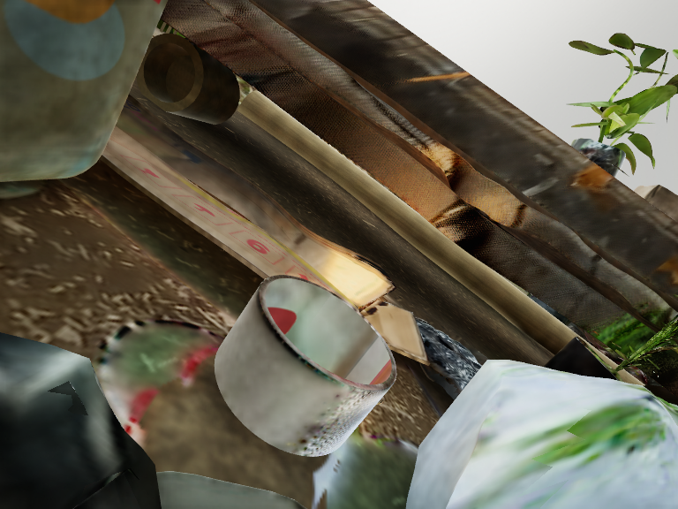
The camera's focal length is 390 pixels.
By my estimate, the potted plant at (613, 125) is 62.1 centimetres from the camera.
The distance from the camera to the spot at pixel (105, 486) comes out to 8.1 centimetres.
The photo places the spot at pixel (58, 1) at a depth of 16.8 centimetres.
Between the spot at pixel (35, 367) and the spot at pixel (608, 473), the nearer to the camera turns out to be the spot at pixel (35, 367).
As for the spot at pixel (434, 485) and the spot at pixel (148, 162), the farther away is the spot at pixel (148, 162).
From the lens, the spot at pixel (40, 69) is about 17.8 centimetres away.
